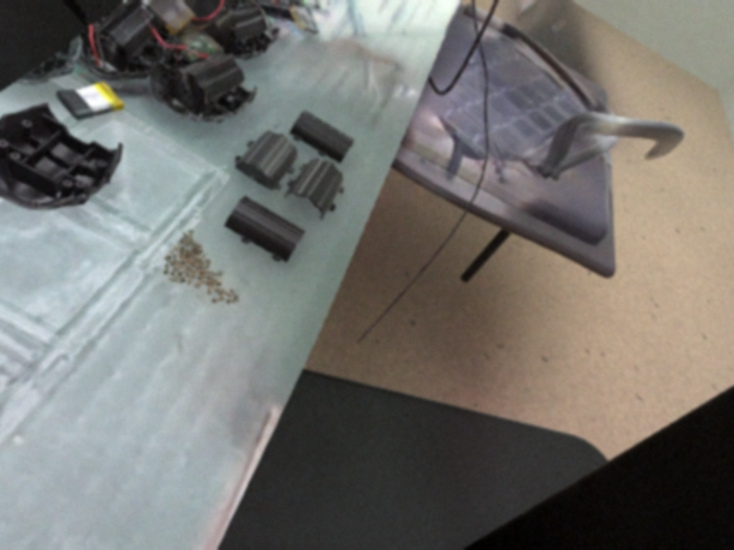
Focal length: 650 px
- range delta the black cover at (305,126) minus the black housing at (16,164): 119mm.
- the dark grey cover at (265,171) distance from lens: 360mm.
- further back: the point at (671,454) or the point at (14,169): The point at (671,454).
